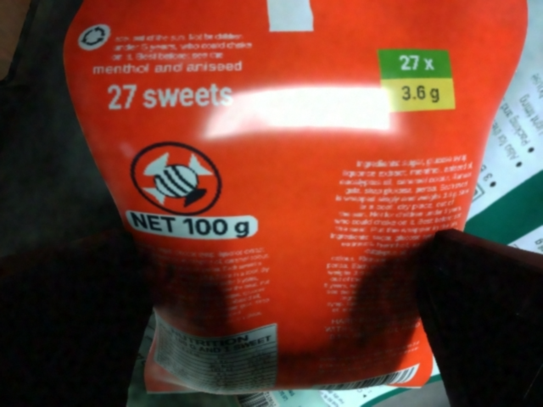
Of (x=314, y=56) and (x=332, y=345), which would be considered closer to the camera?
(x=314, y=56)

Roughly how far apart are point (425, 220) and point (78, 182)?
117 millimetres

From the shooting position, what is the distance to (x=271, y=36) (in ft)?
0.24

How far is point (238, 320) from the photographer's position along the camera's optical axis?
96 mm

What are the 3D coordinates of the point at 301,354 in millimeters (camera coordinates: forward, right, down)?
(107, 9, 46)

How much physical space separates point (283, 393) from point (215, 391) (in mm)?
44

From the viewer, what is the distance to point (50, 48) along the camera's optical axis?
0.311 ft

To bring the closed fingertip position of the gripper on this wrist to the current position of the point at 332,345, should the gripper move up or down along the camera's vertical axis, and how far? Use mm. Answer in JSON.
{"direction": "down", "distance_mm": 32}

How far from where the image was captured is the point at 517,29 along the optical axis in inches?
3.32

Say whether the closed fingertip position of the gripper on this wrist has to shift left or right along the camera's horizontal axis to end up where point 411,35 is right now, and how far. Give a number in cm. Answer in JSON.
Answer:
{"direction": "right", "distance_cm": 2.8}

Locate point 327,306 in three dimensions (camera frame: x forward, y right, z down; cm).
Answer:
(10.1, 1.6, 3.0)

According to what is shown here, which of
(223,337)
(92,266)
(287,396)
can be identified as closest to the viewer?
(92,266)

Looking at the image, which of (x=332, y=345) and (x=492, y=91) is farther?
(x=332, y=345)

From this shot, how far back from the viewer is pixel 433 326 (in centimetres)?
9.1

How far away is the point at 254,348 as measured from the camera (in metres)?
0.10

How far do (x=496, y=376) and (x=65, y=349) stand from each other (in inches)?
3.41

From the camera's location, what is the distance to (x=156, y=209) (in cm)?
7.9

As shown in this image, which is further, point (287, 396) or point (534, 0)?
point (287, 396)

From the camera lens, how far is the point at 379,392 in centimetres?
18.0

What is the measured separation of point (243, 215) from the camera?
0.270 ft

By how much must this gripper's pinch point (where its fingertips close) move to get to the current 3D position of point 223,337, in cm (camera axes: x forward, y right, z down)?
(-1.1, -1.6, 2.7)

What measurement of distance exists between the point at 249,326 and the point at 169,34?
0.08 m

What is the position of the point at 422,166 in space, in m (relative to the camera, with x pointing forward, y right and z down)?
(0.080, 0.035, -0.008)

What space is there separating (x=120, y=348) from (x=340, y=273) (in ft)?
0.19

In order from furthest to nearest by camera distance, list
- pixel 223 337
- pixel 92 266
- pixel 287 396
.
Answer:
1. pixel 287 396
2. pixel 223 337
3. pixel 92 266

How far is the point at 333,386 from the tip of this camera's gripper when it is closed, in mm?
56
